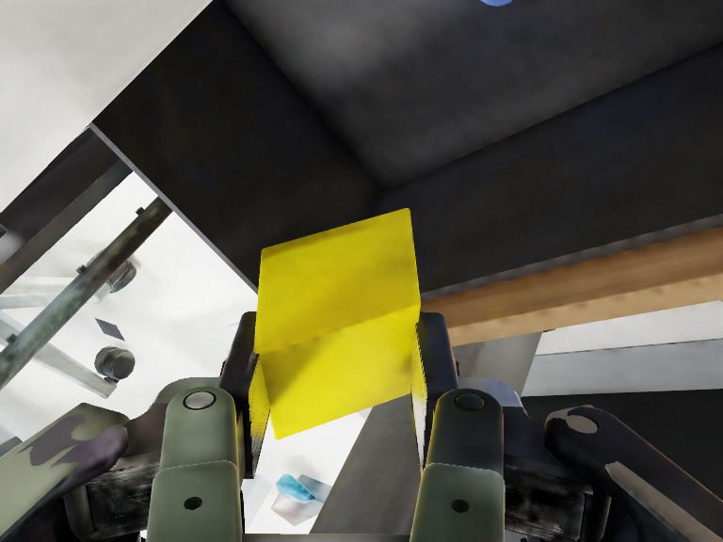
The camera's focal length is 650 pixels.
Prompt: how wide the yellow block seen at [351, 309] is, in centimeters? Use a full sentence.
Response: The width across the yellow block seen at [351, 309] works out to 4 centimeters.

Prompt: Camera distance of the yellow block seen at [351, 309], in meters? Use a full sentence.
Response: Along the camera's viewing axis, the yellow block seen at [351, 309] is 0.14 meters out.

